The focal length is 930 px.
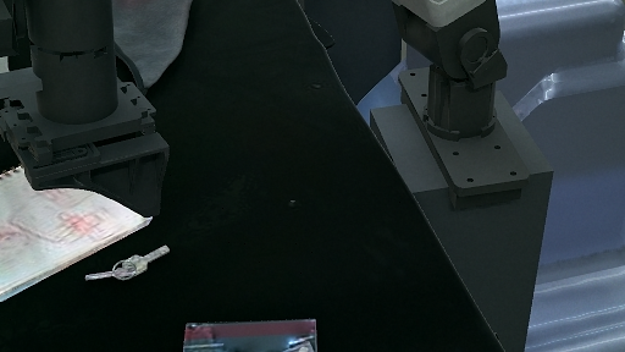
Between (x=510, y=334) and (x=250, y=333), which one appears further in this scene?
(x=510, y=334)

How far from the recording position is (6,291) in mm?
753

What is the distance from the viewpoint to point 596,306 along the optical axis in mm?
1206

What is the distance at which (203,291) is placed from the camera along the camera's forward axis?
0.751m

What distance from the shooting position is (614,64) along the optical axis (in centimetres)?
108.7

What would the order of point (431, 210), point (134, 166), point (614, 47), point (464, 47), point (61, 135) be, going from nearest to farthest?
point (61, 135) → point (134, 166) → point (464, 47) → point (431, 210) → point (614, 47)

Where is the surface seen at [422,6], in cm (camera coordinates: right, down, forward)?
(9.1, -14.0, 77.0)

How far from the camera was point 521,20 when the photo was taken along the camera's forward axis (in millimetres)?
1035

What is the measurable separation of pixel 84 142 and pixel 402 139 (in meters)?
0.359

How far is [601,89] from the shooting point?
1.086m

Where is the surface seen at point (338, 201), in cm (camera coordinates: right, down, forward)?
(2.4, 2.2, 83.5)

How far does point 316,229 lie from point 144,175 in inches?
6.82

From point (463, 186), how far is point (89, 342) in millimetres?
341

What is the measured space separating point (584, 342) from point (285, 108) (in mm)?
484

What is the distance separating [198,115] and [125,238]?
0.191 m

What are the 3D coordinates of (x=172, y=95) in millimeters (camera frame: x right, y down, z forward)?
(-147, -84, 979)

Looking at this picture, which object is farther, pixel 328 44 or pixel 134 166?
pixel 328 44

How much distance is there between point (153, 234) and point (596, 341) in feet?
1.975

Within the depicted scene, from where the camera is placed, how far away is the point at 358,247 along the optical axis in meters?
0.786

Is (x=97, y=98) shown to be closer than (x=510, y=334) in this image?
Yes

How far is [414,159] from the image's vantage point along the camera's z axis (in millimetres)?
883

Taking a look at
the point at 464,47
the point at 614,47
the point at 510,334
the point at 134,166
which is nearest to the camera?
the point at 134,166

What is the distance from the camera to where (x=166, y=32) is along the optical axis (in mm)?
1046
